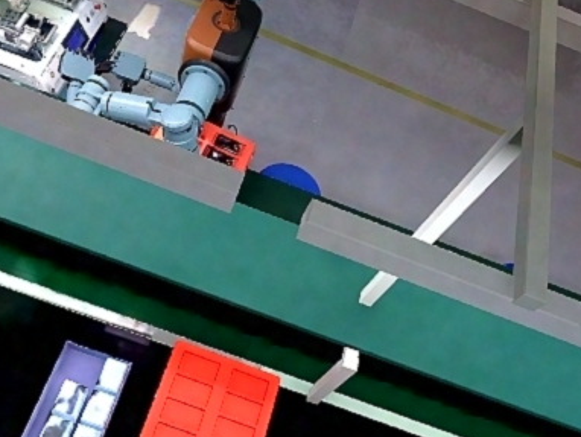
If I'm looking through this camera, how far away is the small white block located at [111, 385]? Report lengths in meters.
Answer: approximately 1.7m
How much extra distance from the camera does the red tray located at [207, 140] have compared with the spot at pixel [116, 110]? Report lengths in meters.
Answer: approximately 0.3m
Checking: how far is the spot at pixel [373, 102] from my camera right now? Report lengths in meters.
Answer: approximately 3.8m
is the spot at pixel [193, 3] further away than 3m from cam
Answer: yes
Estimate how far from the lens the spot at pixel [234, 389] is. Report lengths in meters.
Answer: approximately 1.7m
